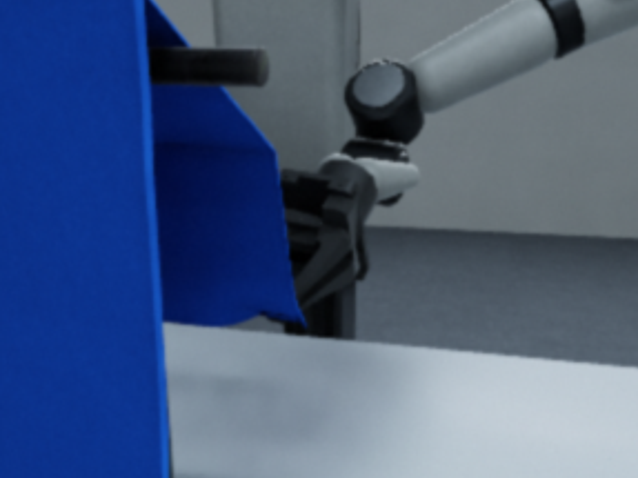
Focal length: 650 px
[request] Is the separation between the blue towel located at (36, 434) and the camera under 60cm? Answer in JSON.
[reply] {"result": true}
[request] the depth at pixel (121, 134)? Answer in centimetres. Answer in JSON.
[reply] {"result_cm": 26.3}
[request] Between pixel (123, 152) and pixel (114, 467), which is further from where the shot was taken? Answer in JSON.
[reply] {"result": "pixel (114, 467)"}
